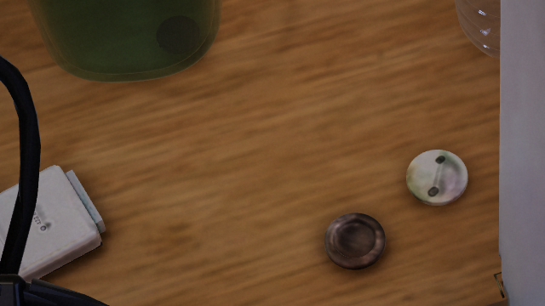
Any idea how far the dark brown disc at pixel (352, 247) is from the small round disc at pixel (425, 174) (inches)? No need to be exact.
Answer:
2 inches.
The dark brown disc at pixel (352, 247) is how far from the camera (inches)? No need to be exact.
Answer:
38 inches.
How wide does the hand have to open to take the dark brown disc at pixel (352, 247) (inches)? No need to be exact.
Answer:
1 inch.
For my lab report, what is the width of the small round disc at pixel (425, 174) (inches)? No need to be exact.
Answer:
1 inch.
